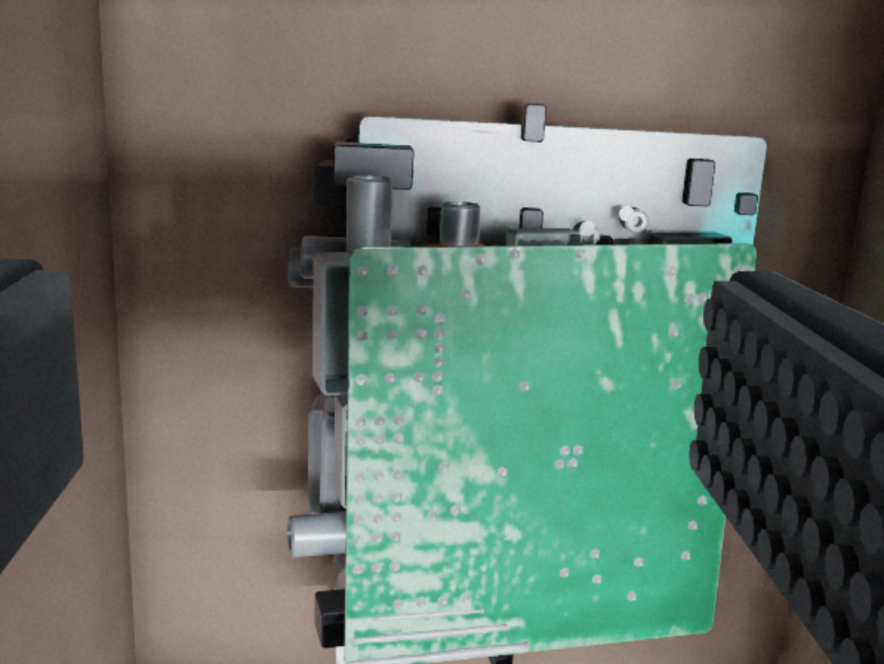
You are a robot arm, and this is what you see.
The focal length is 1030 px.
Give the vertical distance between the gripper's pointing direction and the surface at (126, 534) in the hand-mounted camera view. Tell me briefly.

Target offset 9 cm down.

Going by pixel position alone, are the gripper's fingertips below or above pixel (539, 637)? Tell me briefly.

The gripper's fingertips appear above pixel (539, 637) in the picture.

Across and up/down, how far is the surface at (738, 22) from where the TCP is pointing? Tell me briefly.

Go 8 cm to the right and 4 cm up.

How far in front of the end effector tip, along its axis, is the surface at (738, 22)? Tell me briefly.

Roughly 13 cm ahead of the tips.

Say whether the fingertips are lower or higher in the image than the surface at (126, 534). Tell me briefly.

The fingertips are higher in the image.

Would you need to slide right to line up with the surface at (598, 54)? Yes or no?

Yes.

